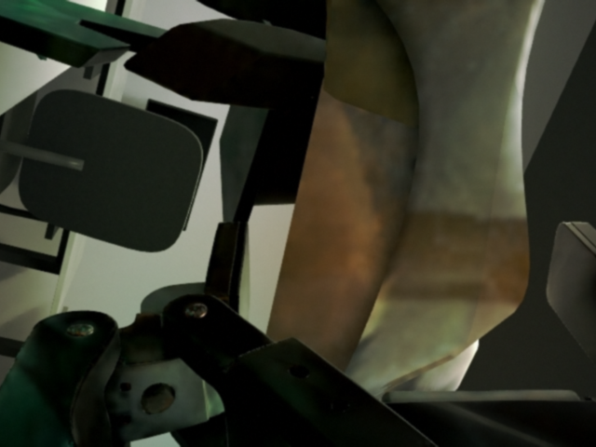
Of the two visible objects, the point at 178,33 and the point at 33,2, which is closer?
the point at 178,33

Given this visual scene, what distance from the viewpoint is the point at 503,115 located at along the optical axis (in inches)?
5.35

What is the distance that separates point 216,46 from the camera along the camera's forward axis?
0.146m

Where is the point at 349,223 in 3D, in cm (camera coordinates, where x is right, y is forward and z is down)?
(1.2, 15.6, 0.0)

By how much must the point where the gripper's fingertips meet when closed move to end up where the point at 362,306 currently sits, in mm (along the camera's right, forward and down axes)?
(-8, -11, 14)

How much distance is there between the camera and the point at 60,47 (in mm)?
154

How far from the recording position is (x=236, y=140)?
0.223 metres

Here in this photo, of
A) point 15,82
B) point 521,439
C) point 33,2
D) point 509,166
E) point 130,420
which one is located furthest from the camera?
point 15,82

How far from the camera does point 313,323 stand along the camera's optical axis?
165mm

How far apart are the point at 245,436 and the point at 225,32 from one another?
8.9 cm

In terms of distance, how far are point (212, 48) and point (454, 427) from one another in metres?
0.093

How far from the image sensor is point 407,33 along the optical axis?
0.121 m

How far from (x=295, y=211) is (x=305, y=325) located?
1.19 inches

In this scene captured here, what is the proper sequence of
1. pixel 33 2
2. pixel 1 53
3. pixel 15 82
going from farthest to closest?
1. pixel 15 82
2. pixel 1 53
3. pixel 33 2

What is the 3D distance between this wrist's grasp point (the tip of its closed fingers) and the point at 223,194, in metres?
0.066

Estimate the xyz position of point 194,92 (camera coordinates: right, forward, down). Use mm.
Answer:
(-23, 151, -29)

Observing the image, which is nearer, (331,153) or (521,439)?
(521,439)

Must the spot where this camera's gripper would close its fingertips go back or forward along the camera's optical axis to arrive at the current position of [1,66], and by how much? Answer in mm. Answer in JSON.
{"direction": "forward", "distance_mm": 281}

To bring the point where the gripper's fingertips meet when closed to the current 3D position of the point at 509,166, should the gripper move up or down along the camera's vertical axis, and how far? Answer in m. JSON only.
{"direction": "up", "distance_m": 0.018}

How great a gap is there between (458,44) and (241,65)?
0.046 metres

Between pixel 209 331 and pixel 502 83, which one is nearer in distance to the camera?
pixel 209 331

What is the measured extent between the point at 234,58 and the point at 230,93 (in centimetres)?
1.0

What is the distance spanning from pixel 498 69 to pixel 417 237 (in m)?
0.038

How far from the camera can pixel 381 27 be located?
0.136 meters

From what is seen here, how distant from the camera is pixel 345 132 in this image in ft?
0.482

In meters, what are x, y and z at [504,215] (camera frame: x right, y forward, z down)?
(0.045, 0.150, -0.002)

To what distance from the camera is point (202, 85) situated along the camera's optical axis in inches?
5.91
